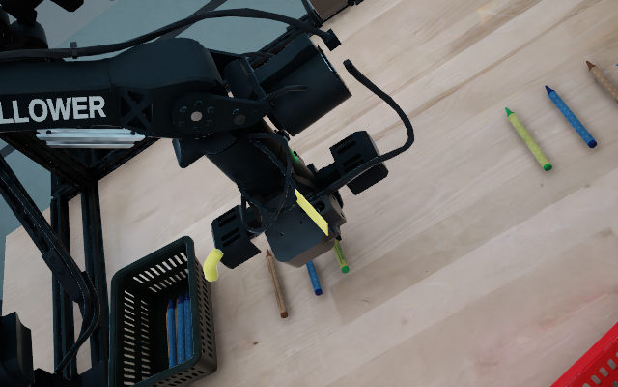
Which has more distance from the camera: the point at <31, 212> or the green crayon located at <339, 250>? the point at <31, 212>
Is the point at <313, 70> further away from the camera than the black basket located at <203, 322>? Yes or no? no
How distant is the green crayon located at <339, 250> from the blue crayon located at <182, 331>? about 0.202 m
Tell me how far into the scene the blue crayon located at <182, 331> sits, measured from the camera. about 0.773 m
